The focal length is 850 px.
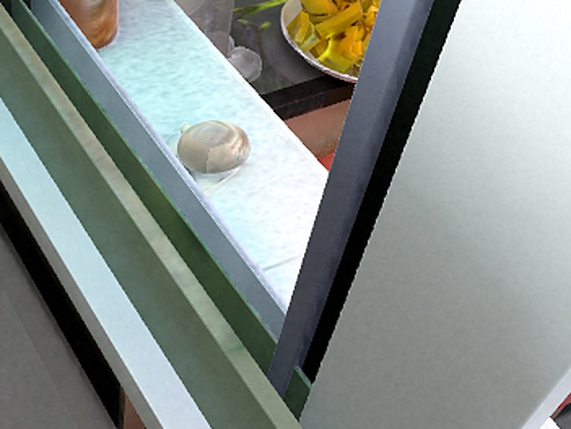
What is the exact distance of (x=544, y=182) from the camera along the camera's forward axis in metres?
0.26

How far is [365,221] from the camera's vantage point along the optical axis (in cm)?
35.9

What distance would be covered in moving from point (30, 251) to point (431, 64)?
1.41 metres

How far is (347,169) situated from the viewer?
13.62 inches

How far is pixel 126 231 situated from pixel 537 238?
0.961ft

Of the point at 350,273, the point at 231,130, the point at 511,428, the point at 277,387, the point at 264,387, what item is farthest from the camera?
the point at 231,130

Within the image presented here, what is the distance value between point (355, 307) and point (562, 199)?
132 millimetres

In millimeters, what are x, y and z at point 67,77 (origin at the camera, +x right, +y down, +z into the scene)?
(-152, -96, 594)

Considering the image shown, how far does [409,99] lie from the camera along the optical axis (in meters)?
0.31

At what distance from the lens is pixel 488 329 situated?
0.30m

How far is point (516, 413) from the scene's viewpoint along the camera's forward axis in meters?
0.30

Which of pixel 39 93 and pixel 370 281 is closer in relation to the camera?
pixel 370 281

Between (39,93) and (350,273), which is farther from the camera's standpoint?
(39,93)

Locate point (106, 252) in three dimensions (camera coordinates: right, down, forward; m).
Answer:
(-0.117, 0.025, 0.553)

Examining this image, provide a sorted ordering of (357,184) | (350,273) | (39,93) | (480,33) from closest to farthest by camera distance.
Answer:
(480,33)
(357,184)
(350,273)
(39,93)

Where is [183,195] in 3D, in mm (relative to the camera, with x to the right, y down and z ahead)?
(-65, -12, 536)

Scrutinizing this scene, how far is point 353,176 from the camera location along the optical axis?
0.34 metres

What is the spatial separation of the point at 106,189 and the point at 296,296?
0.16 meters

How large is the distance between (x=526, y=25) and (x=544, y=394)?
0.12 m

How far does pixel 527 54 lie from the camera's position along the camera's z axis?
0.25 meters

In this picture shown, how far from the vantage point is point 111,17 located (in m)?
0.71

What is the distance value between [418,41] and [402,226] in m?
0.07

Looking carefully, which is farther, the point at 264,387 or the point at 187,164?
the point at 187,164
